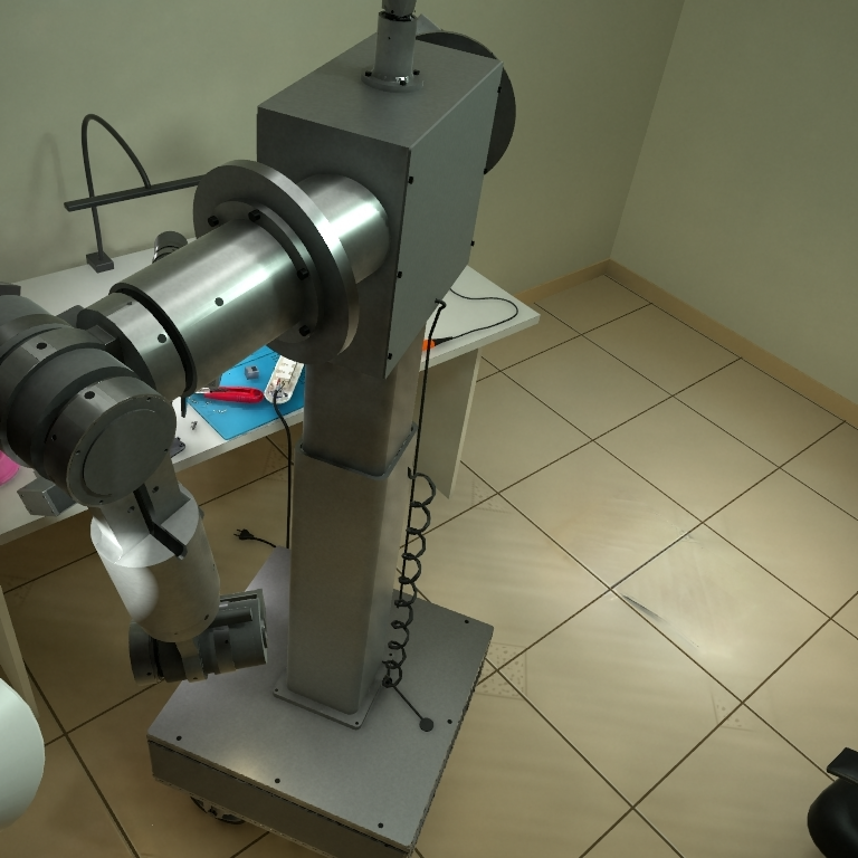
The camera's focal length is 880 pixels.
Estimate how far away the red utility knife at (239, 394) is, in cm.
174.5
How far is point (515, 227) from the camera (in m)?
3.342
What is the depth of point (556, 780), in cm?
207.9
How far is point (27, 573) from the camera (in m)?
2.339
